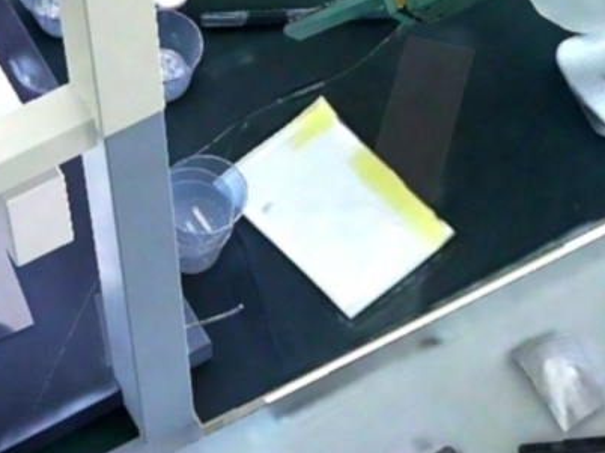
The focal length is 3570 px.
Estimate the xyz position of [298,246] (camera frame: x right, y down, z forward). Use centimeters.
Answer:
(-0.3, 1.4, 259.2)

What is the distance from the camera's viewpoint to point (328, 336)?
8.407 feet

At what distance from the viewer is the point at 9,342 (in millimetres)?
2535

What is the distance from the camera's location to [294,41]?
8.768 feet

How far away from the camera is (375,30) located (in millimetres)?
2676

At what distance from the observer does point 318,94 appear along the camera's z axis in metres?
2.652

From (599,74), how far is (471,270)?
0.182m

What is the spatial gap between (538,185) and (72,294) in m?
0.351

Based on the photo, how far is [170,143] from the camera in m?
2.635

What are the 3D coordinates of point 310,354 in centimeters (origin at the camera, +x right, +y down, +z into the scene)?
(0.6, 9.2, 255.6)

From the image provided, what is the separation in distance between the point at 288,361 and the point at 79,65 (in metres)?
0.520

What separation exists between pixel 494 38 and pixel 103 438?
43.1 centimetres

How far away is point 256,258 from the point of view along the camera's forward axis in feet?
8.502

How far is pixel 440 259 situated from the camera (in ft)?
8.494
